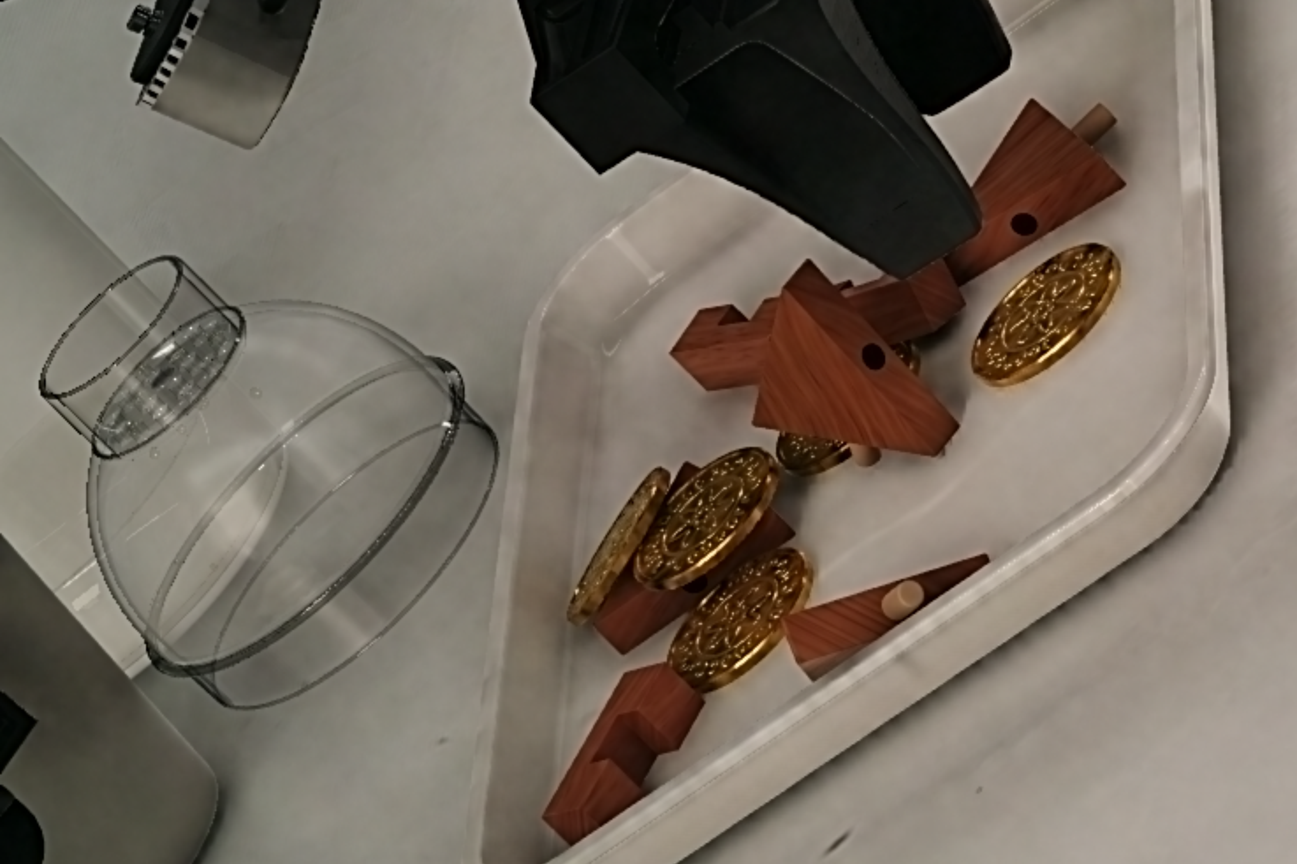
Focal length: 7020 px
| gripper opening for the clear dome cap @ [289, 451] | 0.08 m |
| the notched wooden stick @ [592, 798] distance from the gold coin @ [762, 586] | 0.06 m |
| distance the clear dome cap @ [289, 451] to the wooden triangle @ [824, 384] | 0.16 m |
